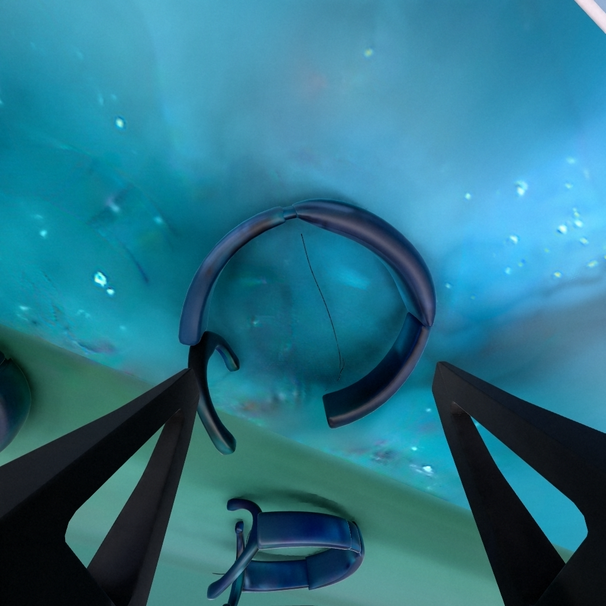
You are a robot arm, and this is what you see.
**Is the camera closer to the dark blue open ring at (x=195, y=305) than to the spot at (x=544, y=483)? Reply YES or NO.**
YES.

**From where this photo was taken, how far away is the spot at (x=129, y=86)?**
Approximately 168 mm.

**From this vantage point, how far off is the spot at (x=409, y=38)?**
Approximately 159 mm.

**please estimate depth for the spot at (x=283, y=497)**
Approximately 349 mm.

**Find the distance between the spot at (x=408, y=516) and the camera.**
Approximately 368 mm.

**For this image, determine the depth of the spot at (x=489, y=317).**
Approximately 237 mm.

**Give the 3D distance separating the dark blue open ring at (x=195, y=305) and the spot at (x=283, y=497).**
Approximately 278 mm.

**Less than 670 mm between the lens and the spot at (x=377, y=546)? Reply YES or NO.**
YES.

